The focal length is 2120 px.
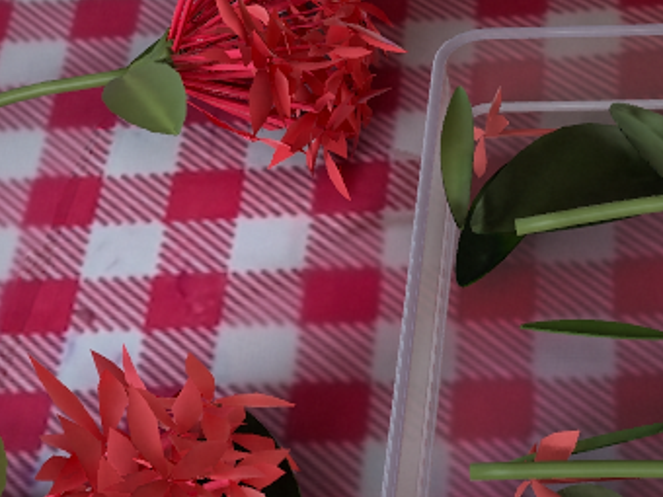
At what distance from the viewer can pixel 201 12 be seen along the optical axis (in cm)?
32.8

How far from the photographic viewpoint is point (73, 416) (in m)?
0.249

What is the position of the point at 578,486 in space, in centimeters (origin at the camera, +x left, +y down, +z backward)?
(-3.1, 3.0, -26.3)

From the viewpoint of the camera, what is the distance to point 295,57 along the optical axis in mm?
301

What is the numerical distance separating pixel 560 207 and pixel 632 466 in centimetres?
4.8

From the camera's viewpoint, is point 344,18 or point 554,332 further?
point 344,18

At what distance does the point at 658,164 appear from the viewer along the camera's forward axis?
29.3 cm

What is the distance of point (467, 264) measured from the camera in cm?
29.5

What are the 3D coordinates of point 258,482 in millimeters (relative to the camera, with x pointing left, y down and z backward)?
(9, 28, -254)

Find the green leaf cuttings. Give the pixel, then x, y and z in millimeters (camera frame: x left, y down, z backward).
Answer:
(576, 174), at (-34, -10, -296)

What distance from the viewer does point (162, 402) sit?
0.260m

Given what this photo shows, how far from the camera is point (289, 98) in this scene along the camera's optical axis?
0.301 meters

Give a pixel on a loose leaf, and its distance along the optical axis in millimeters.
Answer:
[585,496], 262 millimeters

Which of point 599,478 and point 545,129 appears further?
point 545,129

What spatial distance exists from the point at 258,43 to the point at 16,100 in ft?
0.180

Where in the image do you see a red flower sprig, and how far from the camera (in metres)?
[149, 86], 0.315 metres

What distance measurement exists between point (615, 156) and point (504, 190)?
0.054ft

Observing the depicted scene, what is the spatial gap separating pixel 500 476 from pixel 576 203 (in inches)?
1.92

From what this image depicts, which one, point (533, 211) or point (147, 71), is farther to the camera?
point (147, 71)

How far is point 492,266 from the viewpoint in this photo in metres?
0.294
